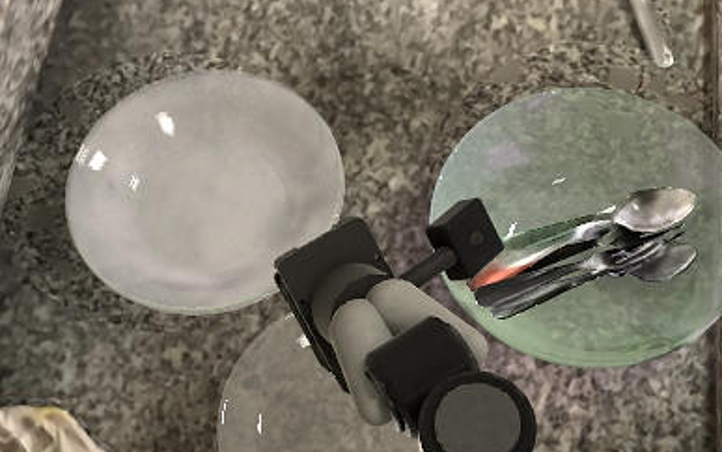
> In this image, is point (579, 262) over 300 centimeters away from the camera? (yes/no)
no
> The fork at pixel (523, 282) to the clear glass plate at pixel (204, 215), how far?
27.1 centimeters
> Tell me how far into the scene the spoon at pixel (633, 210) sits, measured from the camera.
106.1 centimeters
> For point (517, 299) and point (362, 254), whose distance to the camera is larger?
point (517, 299)
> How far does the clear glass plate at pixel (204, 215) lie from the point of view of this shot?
110.3 centimeters
